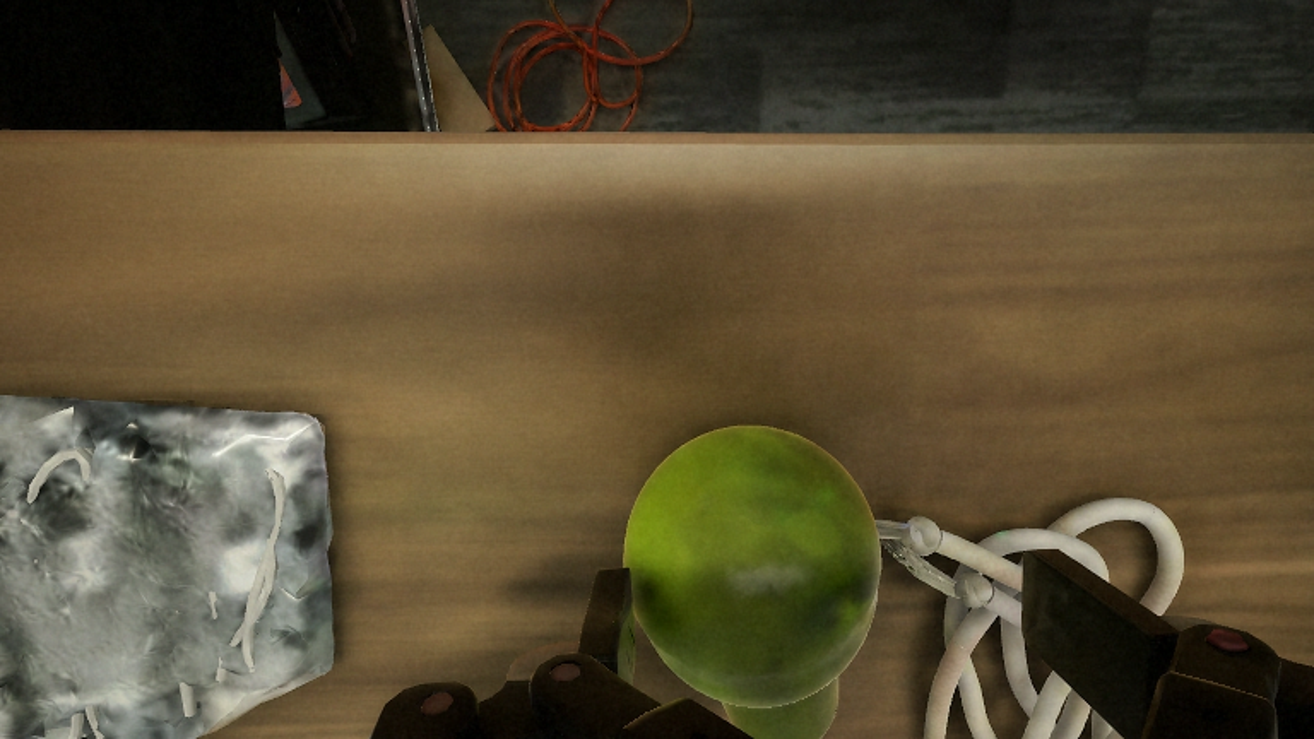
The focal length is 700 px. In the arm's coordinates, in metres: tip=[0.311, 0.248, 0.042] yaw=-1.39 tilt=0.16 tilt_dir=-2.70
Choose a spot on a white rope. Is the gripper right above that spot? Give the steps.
White rope: at (1008, 579)
Going straight down, the gripper lands at: (781, 502)
Gap right in the image ≈ 0.059 m
Gap up in the image ≈ -0.018 m
Image right, in the arm's axes = (cos(yaw), sin(yaw)) = (cos(-1.39), sin(-1.39)) = (0.180, -0.984)
Image up, in the arm's axes = (-sin(yaw), cos(yaw)) = (0.984, 0.180)
Move = gap right * image right + gap up * image up = 0.059 * (0.180, -0.984) + (-0.018) * (0.984, 0.180) = (-0.007, -0.061) m
Goal = tip + move = (0.311, 0.248) + (-0.007, -0.061) = (0.304, 0.187) m
Distance to move = sqrt((-0.007)^2 + (-0.061)^2) = 0.061 m
Lined up (within 0.02 m)? 0.061 >= 0.02, so no
